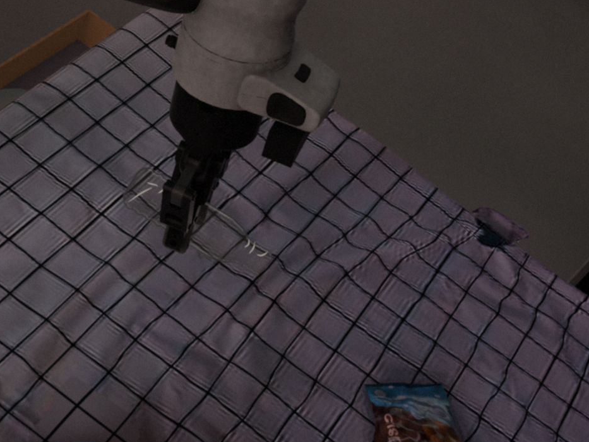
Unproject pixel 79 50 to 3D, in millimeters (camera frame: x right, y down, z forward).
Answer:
(-371, -294, 2255)

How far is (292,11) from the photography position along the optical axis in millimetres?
963

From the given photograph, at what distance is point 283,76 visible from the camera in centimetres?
100.0

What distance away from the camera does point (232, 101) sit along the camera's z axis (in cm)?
100.2

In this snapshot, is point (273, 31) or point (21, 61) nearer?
point (273, 31)

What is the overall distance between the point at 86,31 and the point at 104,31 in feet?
0.122

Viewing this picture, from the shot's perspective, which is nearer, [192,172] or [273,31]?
[273,31]

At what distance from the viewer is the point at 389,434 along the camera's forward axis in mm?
1188

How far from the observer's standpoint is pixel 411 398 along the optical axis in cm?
124.8

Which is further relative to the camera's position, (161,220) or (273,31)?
(161,220)

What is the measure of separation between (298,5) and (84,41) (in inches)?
53.80

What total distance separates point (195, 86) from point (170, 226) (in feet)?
0.452

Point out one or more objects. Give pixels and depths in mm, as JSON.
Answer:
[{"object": "clear bottle", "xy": [221, 245], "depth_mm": 1121}]

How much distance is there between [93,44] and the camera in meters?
2.265

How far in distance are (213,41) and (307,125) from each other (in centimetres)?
9.7

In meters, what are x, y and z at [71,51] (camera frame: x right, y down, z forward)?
(-0.383, -0.292, 2.245)

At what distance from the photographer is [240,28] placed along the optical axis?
962 millimetres

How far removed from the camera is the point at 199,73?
3.257ft
